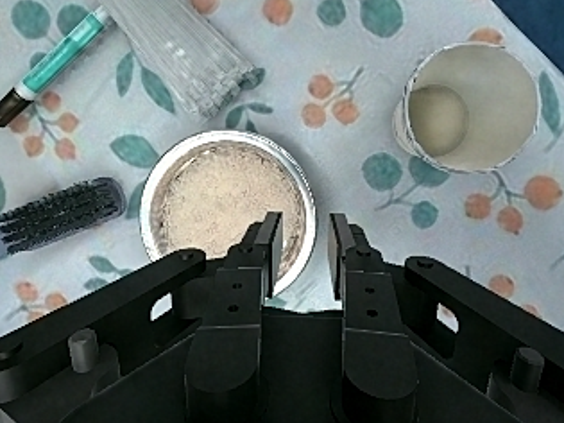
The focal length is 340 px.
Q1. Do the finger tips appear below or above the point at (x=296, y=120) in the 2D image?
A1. below

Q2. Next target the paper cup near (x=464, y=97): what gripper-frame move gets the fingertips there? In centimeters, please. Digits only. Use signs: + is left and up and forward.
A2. (-11.4, +5.9, +12.0)

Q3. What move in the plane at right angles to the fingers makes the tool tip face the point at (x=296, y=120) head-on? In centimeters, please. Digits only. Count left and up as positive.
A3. (+1.0, +4.0)

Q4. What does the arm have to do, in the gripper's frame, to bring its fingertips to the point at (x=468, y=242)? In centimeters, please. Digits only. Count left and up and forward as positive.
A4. (-13.1, -5.6, +12.0)

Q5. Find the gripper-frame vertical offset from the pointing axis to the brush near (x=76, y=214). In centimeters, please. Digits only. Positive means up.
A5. -3.1

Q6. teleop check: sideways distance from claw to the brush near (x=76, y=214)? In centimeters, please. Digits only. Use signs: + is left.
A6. +18.3

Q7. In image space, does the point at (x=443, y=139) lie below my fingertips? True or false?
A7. false

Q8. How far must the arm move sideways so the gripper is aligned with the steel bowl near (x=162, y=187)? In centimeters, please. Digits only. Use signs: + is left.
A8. +11.0

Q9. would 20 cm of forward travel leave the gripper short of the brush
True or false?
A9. false

